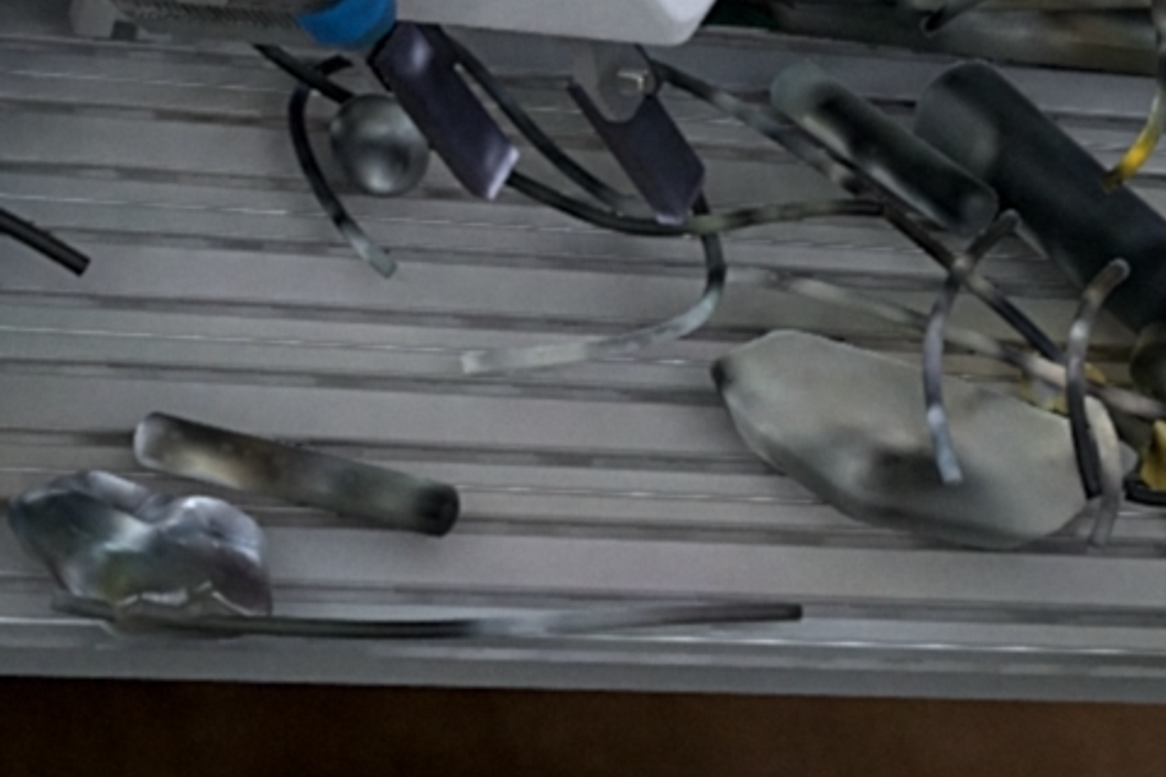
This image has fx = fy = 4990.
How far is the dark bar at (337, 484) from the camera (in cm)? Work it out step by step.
Real size ≈ 9.1 cm
Edges: (134, 434), (458, 515)
Size in the image = √((458 - 134)² + (515 - 434)²) = 334 px
Distance from the camera = focal length · real size / size in the image = 4990 · 9.1 / 334 = 136.0 cm
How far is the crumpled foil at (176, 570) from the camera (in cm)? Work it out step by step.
Real size ≈ 7.1 cm
Edges: (12, 531), (271, 593)
Size in the image = √((271 - 12)² + (593 - 531)²) = 266 px
Distance from the camera = focal length · real size / size in the image = 4990 · 7.1 / 266 = 133.2 cm
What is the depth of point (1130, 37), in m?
1.657
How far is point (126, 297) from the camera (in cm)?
142.6
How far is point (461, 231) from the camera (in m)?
1.491
